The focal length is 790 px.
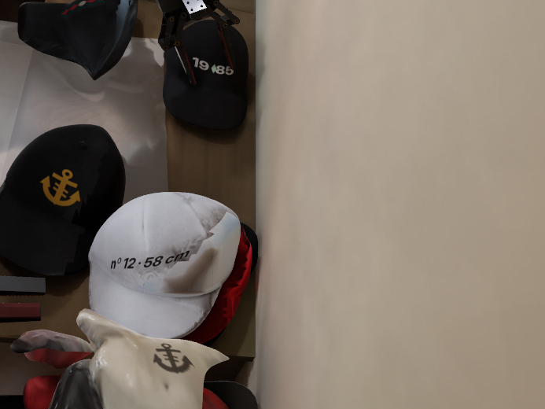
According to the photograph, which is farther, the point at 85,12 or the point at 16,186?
the point at 85,12

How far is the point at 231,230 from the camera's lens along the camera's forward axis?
3.521ft

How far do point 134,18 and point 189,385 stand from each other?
72.4cm

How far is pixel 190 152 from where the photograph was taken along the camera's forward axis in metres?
1.27

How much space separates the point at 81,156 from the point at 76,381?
338 millimetres

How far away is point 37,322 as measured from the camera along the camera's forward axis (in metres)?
1.04

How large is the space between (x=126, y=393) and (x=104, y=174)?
0.36 meters

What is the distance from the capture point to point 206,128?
130.8cm

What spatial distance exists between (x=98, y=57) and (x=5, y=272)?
396 millimetres

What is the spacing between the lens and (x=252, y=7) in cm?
151.4

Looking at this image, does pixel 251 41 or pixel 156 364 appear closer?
pixel 156 364

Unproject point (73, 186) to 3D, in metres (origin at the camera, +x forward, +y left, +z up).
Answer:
(1.071, 0.267, 0.024)

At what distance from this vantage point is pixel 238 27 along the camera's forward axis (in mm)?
1470

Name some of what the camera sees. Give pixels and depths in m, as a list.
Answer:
- white cap (149, 248): 1.012 m
- black cap (53, 193): 1.070 m

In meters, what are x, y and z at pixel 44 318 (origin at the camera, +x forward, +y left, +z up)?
(1.048, 0.297, -0.148)

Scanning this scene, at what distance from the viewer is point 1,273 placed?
3.505 ft

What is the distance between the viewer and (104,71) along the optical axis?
1306 mm

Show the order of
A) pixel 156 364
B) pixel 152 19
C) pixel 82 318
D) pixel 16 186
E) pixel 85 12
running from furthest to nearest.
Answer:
1. pixel 152 19
2. pixel 85 12
3. pixel 16 186
4. pixel 82 318
5. pixel 156 364
